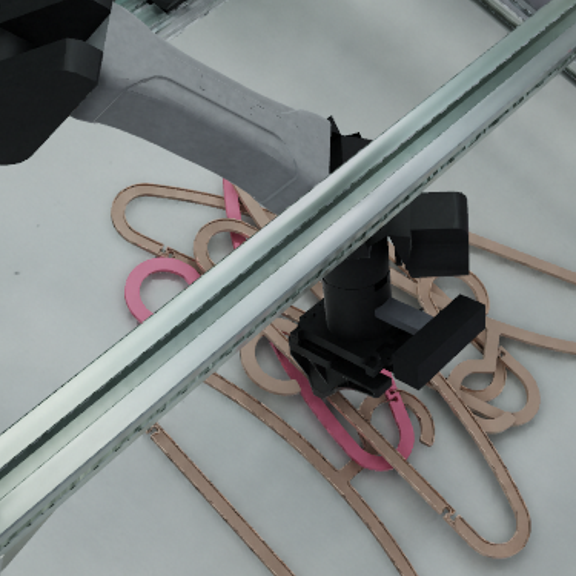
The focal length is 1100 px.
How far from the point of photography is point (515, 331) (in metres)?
1.127

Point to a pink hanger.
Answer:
(320, 409)

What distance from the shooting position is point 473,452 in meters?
1.057

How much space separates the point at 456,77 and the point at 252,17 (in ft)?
2.393

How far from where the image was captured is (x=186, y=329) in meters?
0.468

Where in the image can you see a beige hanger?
(503,478)

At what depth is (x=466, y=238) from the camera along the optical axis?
840mm

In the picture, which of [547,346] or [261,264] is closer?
[261,264]

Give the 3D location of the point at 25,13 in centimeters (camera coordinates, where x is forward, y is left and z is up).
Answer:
(71.3, 16.6, 17.4)

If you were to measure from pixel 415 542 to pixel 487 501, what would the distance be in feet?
0.293

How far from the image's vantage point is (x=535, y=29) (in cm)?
60.9

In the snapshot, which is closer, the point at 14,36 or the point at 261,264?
the point at 261,264

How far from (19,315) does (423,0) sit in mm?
660

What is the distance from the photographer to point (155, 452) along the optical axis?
97.1cm

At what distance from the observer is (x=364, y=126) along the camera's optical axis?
1.229 metres

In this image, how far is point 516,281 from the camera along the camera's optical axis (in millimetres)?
1178

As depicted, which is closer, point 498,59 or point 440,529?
point 498,59

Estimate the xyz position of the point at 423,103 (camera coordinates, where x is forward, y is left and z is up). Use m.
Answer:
(0.558, -0.069, 0.093)

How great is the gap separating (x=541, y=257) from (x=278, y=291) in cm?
78.0
